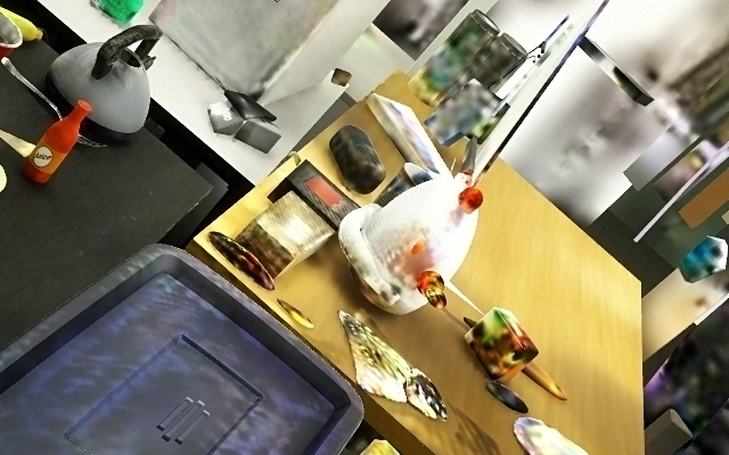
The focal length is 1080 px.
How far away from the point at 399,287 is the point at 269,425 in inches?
21.72

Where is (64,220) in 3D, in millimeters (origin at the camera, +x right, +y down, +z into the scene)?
(-338, -8, 1217)

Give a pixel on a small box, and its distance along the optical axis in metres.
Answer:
[286, 223], 1.427 metres

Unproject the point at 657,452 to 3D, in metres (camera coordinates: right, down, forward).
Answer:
(0.599, 0.459, 2.204)

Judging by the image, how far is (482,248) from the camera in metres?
2.017

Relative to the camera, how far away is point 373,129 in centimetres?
209.5

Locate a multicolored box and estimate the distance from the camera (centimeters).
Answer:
(500,339), 161.2 centimeters

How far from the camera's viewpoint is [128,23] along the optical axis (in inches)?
76.07

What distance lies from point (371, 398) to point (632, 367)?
92.0 cm

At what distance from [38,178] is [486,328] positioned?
718 millimetres

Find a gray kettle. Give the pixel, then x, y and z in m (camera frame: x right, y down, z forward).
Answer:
(95, 66), at (-0.339, -0.203, 1.360)

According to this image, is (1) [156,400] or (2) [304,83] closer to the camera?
(1) [156,400]

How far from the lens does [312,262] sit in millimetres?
1501

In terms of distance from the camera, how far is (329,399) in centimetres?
101.9

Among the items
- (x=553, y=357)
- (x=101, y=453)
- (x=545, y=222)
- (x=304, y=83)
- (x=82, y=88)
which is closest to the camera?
(x=101, y=453)

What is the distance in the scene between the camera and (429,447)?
134.6cm

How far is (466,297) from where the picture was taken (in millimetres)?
1788

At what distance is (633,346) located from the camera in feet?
7.235

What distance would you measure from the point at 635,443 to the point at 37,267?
1109 millimetres

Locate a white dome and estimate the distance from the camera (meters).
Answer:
(414, 255), 1.453 meters

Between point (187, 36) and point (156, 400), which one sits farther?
point (187, 36)
